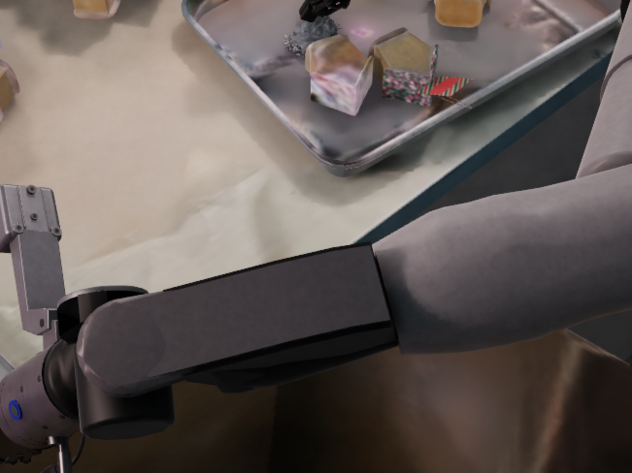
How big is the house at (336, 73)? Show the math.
Real size ~ 7.9 cm
Edges: (325, 105), (349, 37)
Size in pixels = sqrt((349 - 325)**2 + (105 - 37)**2) = 72 px
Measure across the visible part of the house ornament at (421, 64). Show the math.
Real size ~ 6.6 cm
Edges: (415, 103), (426, 43)
Size in pixels = sqrt((426 - 415)**2 + (103 - 43)**2) = 61 px
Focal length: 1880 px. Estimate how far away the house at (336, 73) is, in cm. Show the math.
Distance = focal length * real size / size in pixels = 1880 * 7.9 / 72 = 206.3 cm
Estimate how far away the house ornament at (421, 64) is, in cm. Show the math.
Distance = focal length * real size / size in pixels = 1880 * 6.6 / 61 = 203.4 cm
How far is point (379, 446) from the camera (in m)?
1.725
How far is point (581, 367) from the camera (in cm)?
157.5
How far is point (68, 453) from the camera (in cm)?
122.7
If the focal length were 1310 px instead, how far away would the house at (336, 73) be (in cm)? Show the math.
Distance = focal length * real size / size in pixels = 1310 * 7.9 / 72 = 143.7 cm
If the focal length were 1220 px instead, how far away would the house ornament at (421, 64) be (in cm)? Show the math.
Distance = focal length * real size / size in pixels = 1220 * 6.6 / 61 = 132.0 cm
